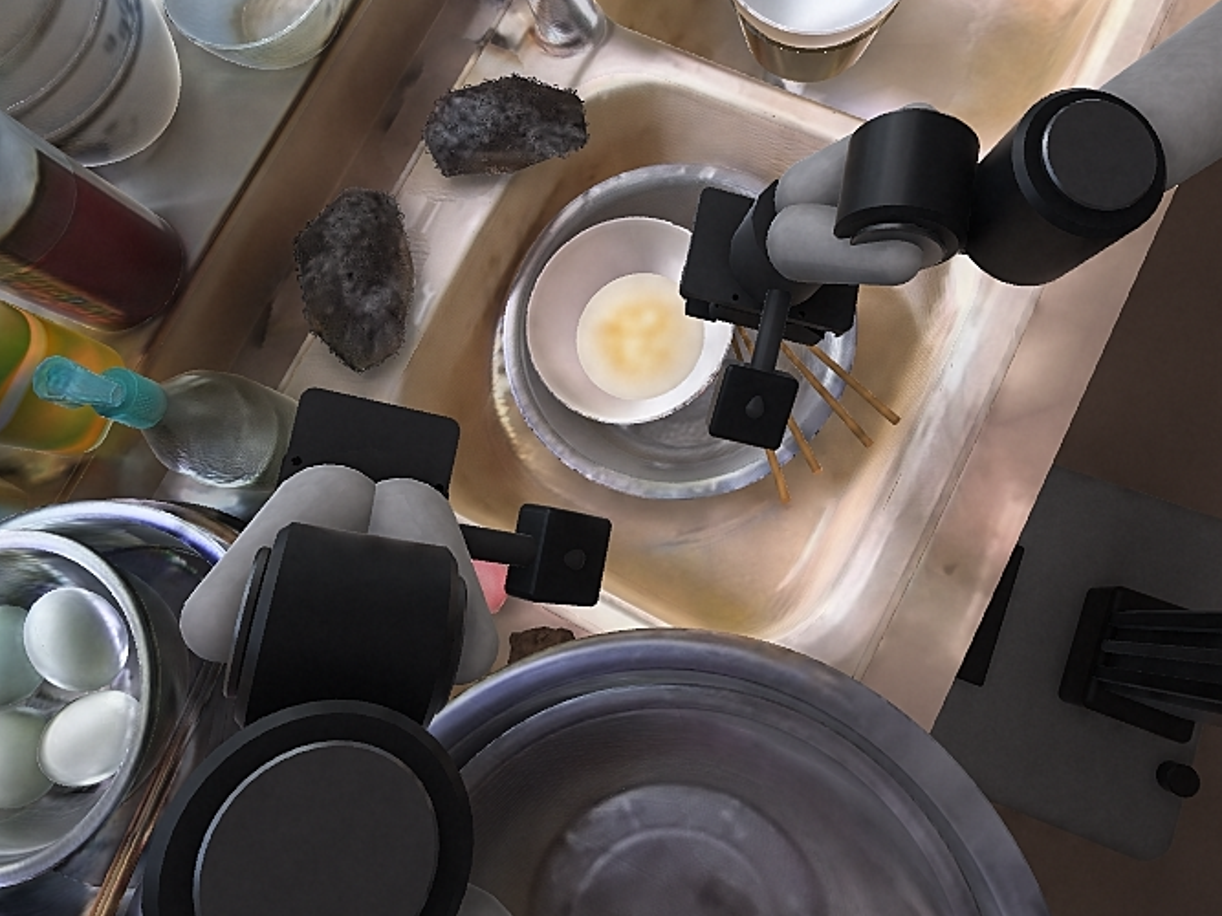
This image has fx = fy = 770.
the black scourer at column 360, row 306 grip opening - 73 millimeters
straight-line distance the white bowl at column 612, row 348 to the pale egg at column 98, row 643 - 393 millimeters
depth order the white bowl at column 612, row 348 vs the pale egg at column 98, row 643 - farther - the white bowl
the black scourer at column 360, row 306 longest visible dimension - 128 millimeters
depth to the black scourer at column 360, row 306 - 514 millimeters
